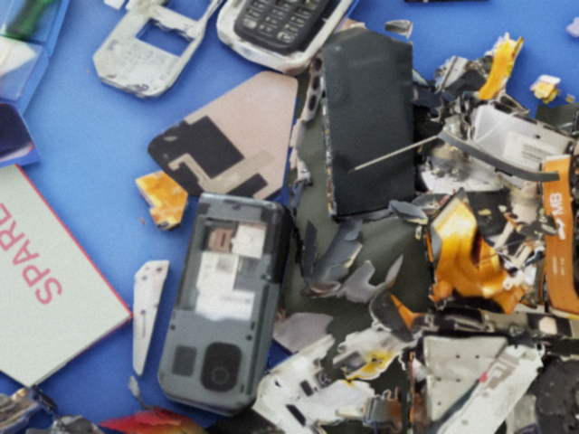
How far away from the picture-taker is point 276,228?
49.9cm

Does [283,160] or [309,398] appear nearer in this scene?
[309,398]

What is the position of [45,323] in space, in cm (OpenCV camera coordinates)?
(-12.6, 5.5, 48.6)

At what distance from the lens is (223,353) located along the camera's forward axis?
0.466 meters

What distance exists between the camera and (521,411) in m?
0.431

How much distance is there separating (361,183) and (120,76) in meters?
0.174

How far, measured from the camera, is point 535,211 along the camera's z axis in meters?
0.454

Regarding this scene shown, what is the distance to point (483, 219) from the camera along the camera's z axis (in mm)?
452

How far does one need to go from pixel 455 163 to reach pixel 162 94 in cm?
18.8

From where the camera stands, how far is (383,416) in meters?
0.438

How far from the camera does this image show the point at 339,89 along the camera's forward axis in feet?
1.732

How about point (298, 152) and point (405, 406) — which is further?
point (298, 152)

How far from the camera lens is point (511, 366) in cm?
43.0

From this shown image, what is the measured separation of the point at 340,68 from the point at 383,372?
0.597 ft

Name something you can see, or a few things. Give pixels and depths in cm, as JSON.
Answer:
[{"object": "dark scrap", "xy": [353, 271], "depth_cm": 46.0}, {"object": "long white strip", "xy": [145, 282], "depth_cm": 49.6}]

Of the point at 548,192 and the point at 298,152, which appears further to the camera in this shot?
the point at 298,152

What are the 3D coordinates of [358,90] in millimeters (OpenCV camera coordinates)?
(38, -69, 520)

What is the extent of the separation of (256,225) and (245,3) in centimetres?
15.4
